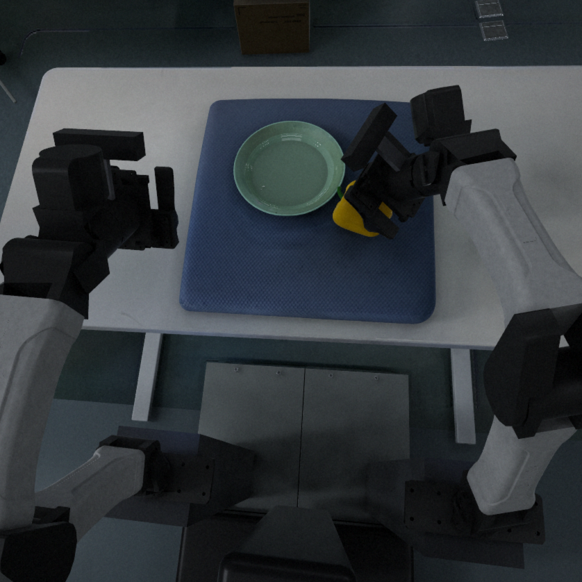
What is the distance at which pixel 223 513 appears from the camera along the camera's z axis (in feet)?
4.609

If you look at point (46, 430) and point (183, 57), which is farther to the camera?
point (183, 57)

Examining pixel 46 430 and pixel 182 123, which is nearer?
pixel 182 123

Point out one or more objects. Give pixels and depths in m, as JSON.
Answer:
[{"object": "green plate", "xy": [294, 166], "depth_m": 0.893}]

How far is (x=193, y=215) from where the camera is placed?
878 mm

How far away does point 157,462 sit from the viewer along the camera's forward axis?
2.184 ft

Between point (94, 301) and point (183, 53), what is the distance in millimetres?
1767

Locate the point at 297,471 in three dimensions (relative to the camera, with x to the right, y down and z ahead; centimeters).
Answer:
(2.0, 57.4, 152.9)

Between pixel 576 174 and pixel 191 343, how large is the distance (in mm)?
1285

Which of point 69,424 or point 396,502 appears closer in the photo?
point 396,502

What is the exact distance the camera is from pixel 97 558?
4.968ft

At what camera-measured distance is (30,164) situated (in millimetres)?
986

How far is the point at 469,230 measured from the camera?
512mm

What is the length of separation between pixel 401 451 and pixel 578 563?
595mm

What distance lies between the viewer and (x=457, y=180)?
1.647 ft

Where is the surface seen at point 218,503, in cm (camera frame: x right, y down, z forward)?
(-15.1, 43.9, 99.0)

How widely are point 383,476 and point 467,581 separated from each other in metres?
0.589

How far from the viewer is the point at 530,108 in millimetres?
981
